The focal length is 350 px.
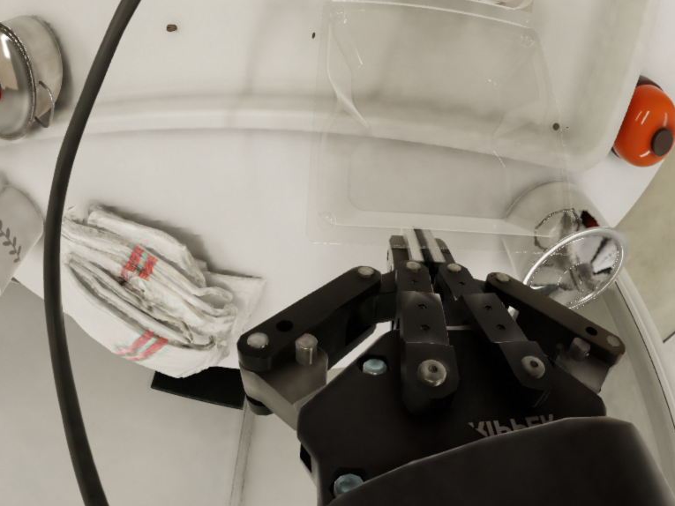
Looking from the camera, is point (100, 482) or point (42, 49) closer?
point (100, 482)

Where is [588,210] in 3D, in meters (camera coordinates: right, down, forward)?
(0.184, -0.031, 0.205)

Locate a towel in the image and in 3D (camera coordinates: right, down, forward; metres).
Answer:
(150, 339), at (-0.169, 0.078, 0.274)

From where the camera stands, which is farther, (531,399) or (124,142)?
(124,142)

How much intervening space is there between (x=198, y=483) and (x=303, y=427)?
2.100 ft

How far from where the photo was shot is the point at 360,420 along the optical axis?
69mm

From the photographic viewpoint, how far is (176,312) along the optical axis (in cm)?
27.4

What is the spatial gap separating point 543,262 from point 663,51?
0.655 ft

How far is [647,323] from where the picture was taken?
0.791 meters

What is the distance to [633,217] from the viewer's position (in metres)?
1.097

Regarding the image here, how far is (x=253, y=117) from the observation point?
0.613 ft

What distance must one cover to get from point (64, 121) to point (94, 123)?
0.109 feet

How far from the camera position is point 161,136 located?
0.228 meters

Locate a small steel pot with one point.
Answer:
(34, 31)

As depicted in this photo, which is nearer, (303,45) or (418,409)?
(418,409)

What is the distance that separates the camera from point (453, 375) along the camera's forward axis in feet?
0.233

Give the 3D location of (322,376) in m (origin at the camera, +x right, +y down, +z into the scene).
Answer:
(-0.004, 0.033, 0.087)

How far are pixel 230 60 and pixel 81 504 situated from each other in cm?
75.8

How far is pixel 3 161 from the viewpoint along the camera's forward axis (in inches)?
9.19
